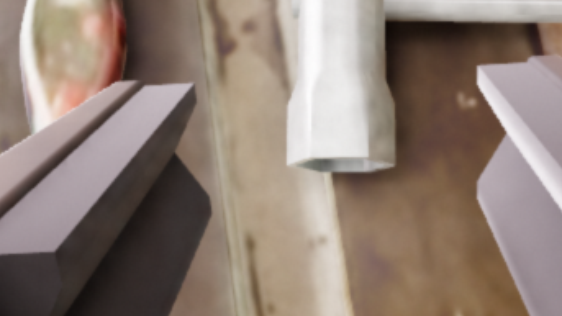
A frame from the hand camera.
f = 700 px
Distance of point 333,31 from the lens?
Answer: 160 mm
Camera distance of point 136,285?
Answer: 81 mm
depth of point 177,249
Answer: 93 mm
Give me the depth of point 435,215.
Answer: 169 mm
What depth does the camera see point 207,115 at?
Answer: 180 mm
